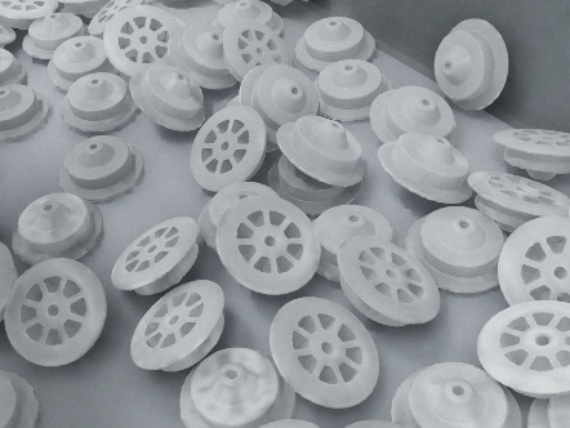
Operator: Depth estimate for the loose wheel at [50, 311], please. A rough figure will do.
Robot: about 21cm
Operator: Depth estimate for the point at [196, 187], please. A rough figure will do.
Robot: about 25cm
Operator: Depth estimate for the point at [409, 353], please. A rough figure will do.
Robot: about 21cm
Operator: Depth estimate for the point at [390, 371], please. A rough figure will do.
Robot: about 20cm
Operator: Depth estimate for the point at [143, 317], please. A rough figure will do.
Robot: about 21cm
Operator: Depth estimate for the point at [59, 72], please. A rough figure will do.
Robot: about 29cm
